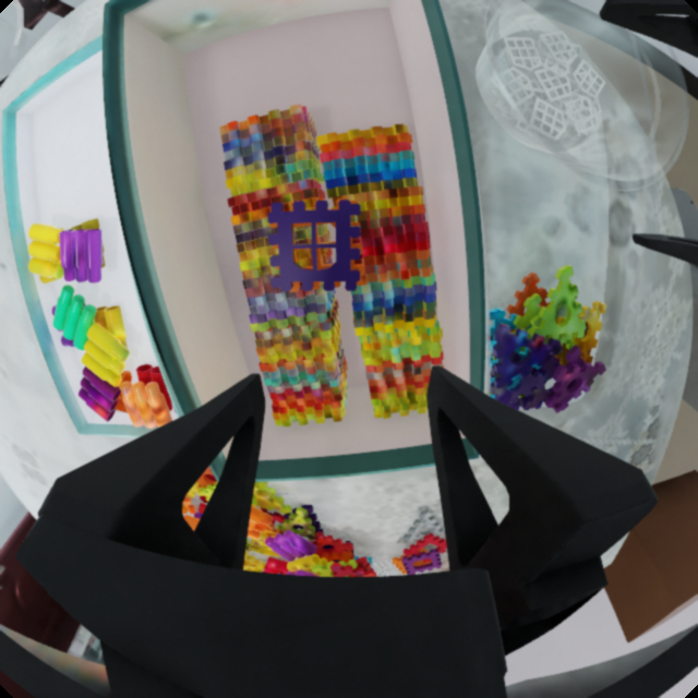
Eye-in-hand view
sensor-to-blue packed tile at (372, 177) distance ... 15.9 cm
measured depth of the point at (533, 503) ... 4.5 cm
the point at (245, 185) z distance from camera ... 15.6 cm
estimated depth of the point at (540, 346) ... 21.0 cm
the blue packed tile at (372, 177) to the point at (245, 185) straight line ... 6.7 cm
